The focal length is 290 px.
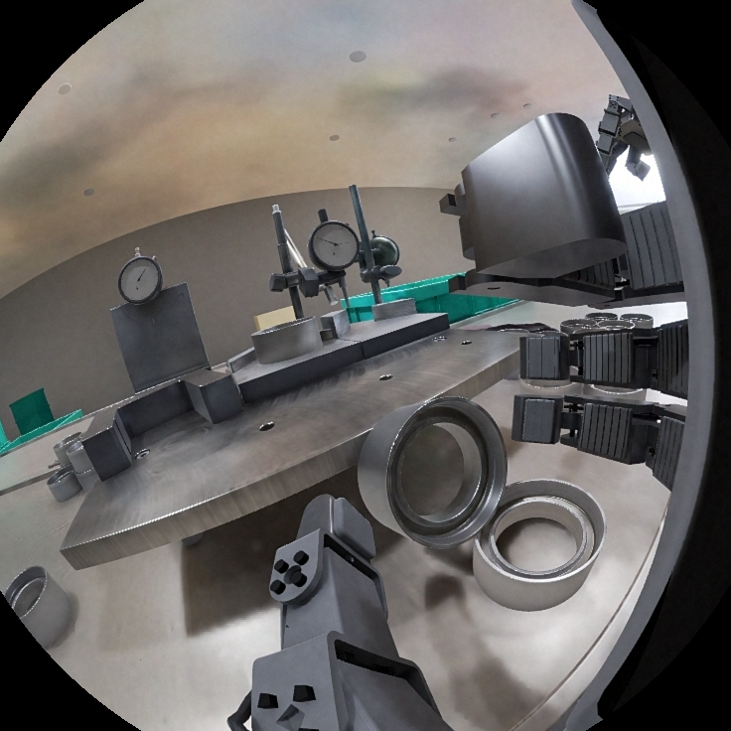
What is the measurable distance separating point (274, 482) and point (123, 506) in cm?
8.9

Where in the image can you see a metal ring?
(480,487)

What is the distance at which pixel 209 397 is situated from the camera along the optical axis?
19.1cm

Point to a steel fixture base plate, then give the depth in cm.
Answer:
(283, 453), 13.8 cm

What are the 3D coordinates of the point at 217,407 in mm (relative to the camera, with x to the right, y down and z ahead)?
(-109, 31, 195)

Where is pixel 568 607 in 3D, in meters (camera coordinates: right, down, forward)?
(0.098, 0.117, 0.083)

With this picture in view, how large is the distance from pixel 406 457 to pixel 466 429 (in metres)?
0.13

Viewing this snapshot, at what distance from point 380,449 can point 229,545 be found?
0.16 m

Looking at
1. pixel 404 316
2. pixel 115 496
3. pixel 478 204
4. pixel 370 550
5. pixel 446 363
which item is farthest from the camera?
pixel 404 316

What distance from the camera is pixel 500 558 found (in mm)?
109

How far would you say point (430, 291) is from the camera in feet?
2.34

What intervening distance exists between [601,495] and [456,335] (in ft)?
0.67

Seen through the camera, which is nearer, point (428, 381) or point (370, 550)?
point (370, 550)

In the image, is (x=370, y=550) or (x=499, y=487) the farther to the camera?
(x=499, y=487)

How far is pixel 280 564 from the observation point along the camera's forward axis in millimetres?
63

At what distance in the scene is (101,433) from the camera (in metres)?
0.13

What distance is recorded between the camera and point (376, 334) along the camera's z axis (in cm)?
29.2

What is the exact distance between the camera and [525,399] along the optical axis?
0.13 meters

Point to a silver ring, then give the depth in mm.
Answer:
(269,344), 264 mm

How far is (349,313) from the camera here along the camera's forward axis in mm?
1018
